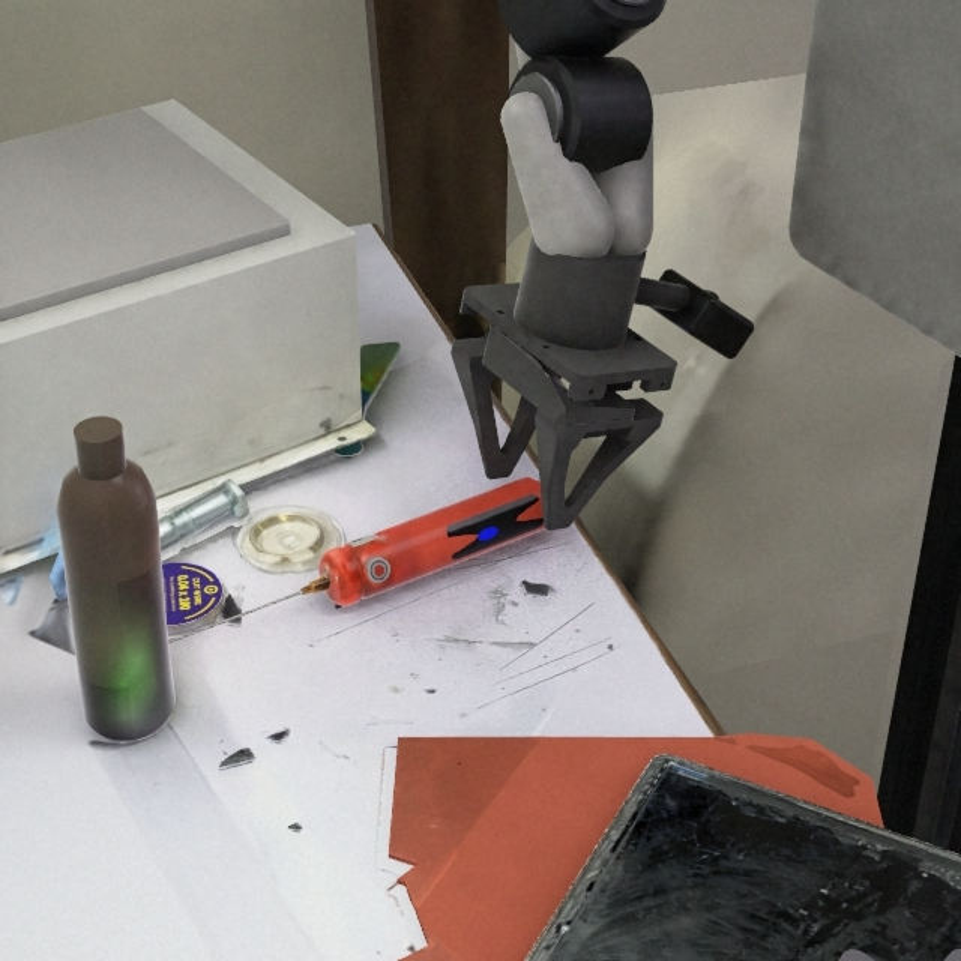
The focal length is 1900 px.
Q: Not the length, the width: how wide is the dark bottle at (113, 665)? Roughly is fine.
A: Just about 4cm.
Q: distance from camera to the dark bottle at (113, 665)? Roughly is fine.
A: 83cm or so.
